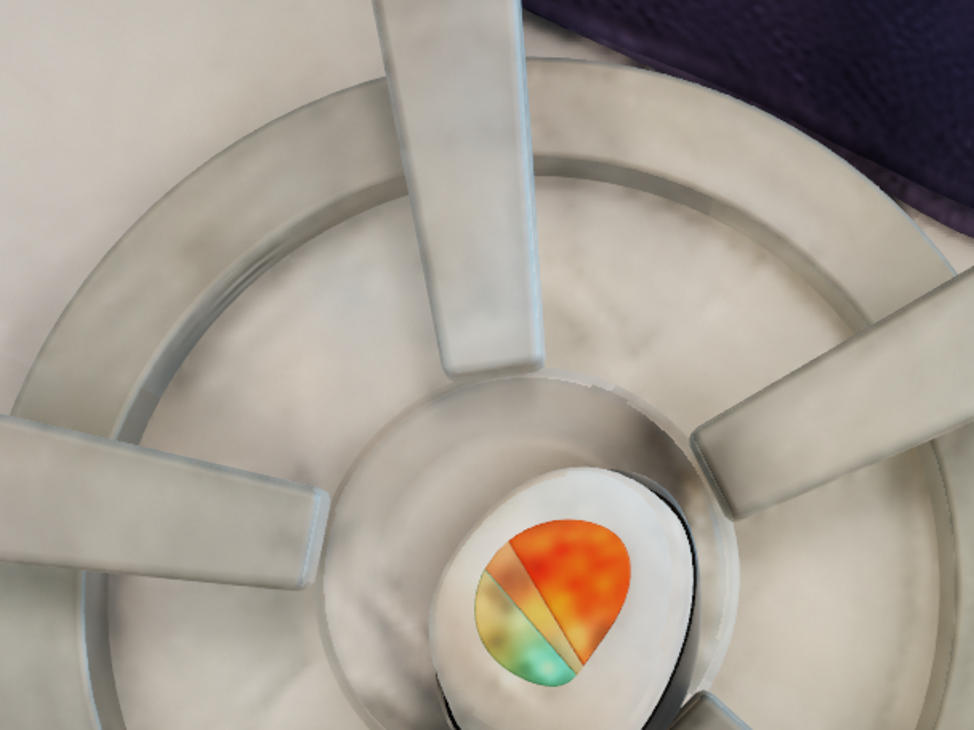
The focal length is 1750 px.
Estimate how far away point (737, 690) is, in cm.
21.2
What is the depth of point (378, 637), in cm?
20.3
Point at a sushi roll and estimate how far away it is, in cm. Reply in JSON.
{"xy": [619, 613], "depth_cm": 17.6}
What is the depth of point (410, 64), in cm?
20.4
